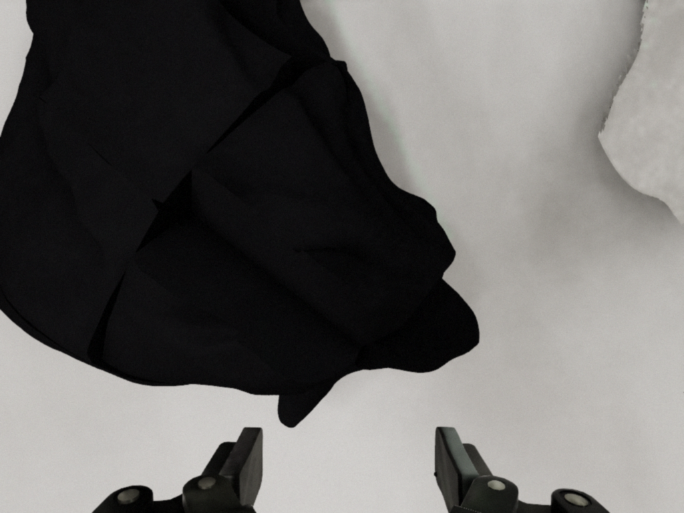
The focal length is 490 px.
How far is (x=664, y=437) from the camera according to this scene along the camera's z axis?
1.108 ft

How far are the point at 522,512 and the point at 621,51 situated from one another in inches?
11.61

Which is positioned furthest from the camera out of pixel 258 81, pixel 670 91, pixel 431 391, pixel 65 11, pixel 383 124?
pixel 431 391

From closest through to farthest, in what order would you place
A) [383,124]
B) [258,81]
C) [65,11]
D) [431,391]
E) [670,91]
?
[258,81], [65,11], [670,91], [383,124], [431,391]

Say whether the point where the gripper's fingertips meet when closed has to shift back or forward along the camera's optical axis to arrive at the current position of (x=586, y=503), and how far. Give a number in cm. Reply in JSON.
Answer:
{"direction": "back", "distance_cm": 6.0}

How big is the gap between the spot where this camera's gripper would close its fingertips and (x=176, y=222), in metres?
0.111

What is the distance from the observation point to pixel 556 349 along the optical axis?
32.5 cm

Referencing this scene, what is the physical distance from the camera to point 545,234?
31.6 centimetres

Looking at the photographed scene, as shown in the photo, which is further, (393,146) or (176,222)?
(393,146)

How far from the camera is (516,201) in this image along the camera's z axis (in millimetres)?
312

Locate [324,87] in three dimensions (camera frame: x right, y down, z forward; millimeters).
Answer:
(-7, -71, 204)

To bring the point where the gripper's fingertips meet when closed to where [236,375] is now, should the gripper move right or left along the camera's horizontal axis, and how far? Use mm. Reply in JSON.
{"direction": "left", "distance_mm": 41}

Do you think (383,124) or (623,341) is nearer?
(383,124)

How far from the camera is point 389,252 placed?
0.587ft

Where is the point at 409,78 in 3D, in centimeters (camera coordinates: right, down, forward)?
(4.2, -11.0, 30.0)

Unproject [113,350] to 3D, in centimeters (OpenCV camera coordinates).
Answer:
(-9.5, 3.9, 20.3)

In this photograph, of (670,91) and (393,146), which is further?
(393,146)

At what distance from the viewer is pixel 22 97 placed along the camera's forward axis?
9.24 inches

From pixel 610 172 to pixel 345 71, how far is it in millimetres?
202

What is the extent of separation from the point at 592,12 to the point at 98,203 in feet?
1.000

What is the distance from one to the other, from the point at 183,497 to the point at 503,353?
0.810 ft

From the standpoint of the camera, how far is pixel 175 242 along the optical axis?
0.193 metres

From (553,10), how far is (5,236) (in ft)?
1.066

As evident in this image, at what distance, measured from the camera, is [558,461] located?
33.5 cm

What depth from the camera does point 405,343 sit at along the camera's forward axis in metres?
0.190

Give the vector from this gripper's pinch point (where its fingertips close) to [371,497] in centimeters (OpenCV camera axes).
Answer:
(1.7, 9.4, 14.7)
